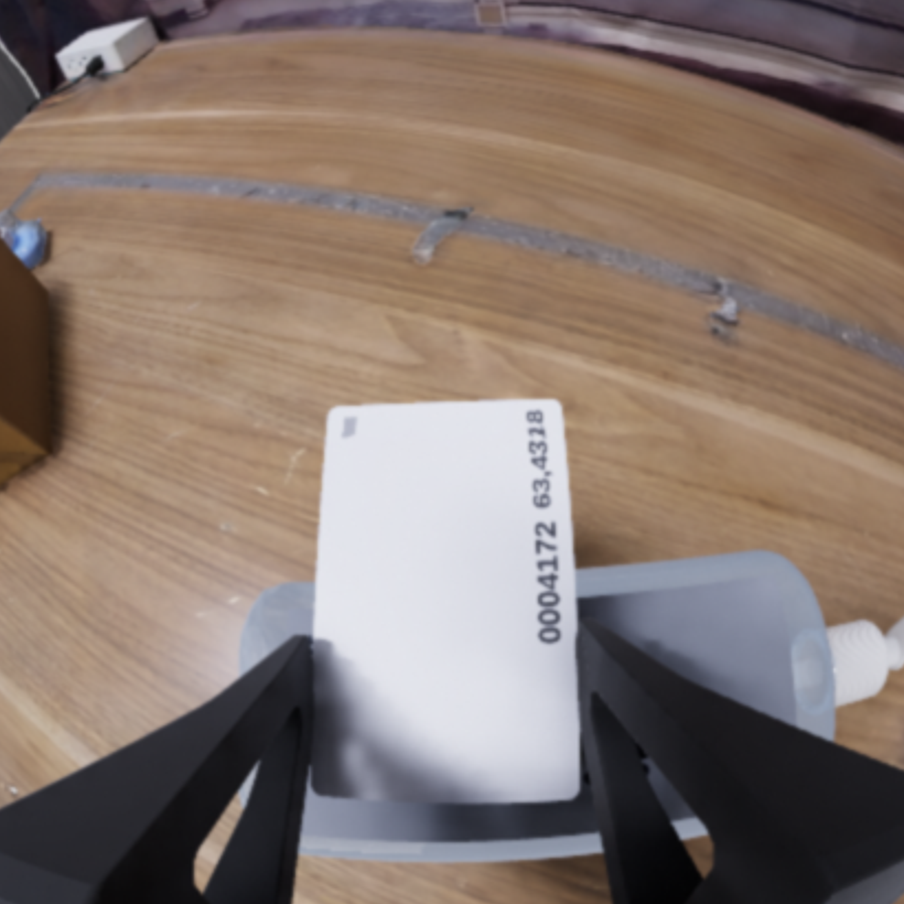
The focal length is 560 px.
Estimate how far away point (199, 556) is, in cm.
24.7
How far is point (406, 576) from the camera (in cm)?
11.5
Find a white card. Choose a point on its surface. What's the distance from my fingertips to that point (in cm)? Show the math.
Where the fingertips would meet: at (442, 655), depth ≈ 10.8 cm
White card: at (444, 675), depth ≈ 10.6 cm
Forward = object depth - fingertip depth = 10.6 - 10.8 = -0.2 cm
Right of the fingertips ≈ 0.0 cm
Down from the fingertips ≈ 0.4 cm
Total distance = √(forward² + right² + down²) = √((-0.2)² + 0.0² + 0.4²) = 0.4 cm
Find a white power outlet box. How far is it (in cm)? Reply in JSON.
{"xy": [137, 36], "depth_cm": 49.7}
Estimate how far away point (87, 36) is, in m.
0.51
